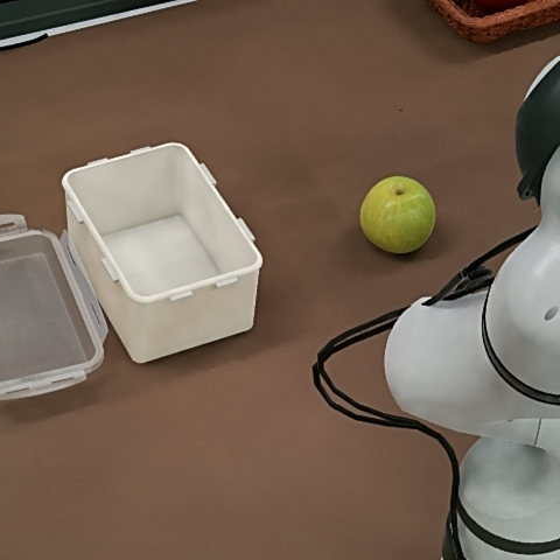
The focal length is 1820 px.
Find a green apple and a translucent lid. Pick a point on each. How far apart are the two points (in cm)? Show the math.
Green apple: pixel (408, 226), depth ≈ 201.8 cm
Translucent lid: pixel (25, 278), depth ≈ 202.1 cm
Offset in the image plane ≈ 42.9 cm
Depth offset = 202.1 - 201.8 = 0.3 cm
Total distance = sqrt(offset in the image plane^2 + depth offset^2) = sqrt(42.9^2 + 0.3^2) = 42.9 cm
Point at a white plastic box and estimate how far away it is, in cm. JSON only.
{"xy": [179, 224], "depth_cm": 208.7}
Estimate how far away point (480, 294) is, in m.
1.412
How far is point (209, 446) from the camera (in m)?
1.854
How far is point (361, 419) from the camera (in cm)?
154.1
